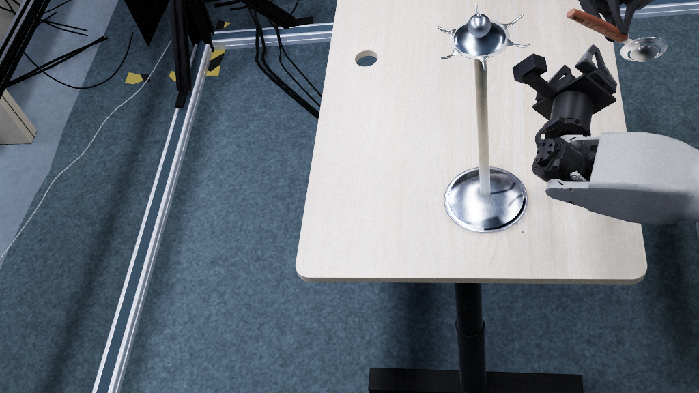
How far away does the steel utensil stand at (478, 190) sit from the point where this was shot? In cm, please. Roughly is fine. Roughly 139 cm.
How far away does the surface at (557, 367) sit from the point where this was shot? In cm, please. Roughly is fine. Roughly 184 cm.
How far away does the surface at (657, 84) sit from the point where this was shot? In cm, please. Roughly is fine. Roughly 232 cm.
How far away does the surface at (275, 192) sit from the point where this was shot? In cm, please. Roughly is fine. Roughly 229 cm.
